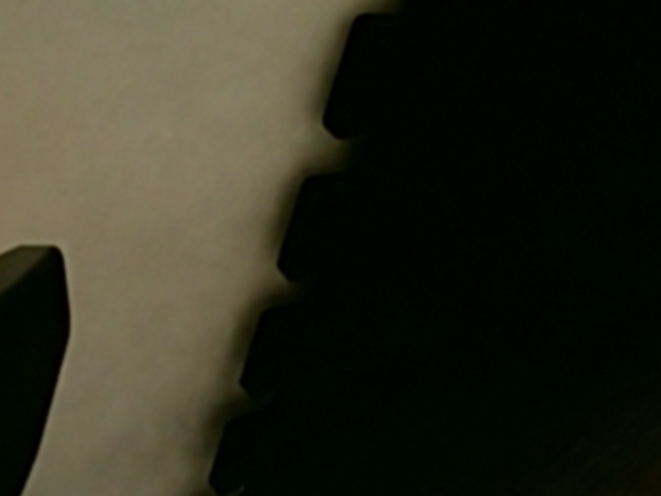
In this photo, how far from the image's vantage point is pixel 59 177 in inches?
10.12

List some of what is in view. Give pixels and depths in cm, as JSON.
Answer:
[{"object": "black mat", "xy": [652, 244], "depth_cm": 53.5}]

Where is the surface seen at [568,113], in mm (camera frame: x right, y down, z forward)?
(85, -48, 386)

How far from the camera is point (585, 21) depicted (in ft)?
1.15

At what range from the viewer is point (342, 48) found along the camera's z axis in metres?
0.30

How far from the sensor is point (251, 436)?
1.320 feet

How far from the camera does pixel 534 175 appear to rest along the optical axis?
1.321 feet

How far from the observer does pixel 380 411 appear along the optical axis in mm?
462

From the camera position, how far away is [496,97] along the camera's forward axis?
1.140ft

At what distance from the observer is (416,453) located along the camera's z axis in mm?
524

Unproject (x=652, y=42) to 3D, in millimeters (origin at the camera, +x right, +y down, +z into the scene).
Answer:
(117, -75, 390)

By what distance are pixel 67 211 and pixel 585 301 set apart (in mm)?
324
